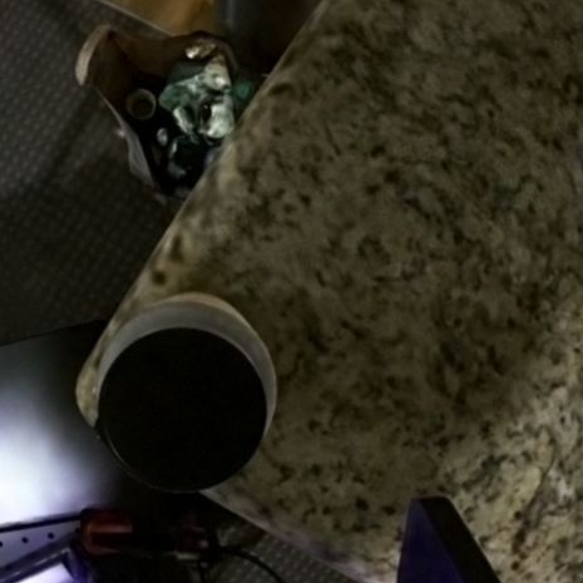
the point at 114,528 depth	44 centimetres
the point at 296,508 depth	24 centimetres
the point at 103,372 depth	15 centimetres
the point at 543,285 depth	26 centimetres
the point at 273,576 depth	122 centimetres
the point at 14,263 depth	113 centimetres
